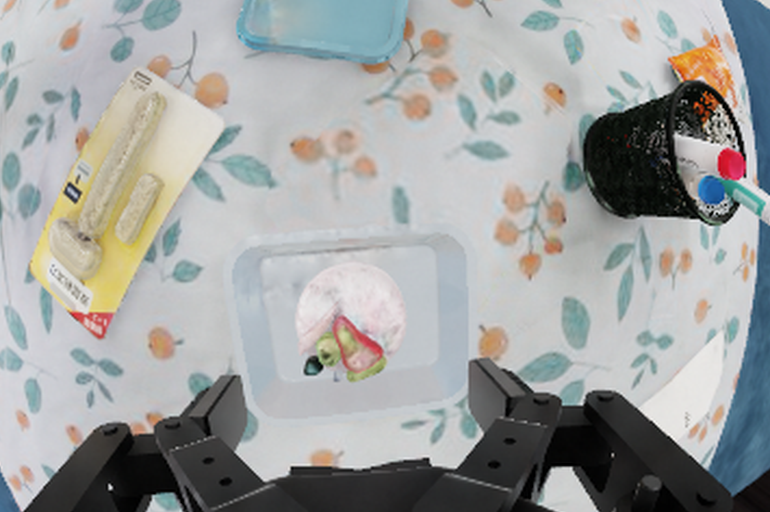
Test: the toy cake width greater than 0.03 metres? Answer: Yes.
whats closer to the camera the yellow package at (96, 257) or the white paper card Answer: The yellow package.
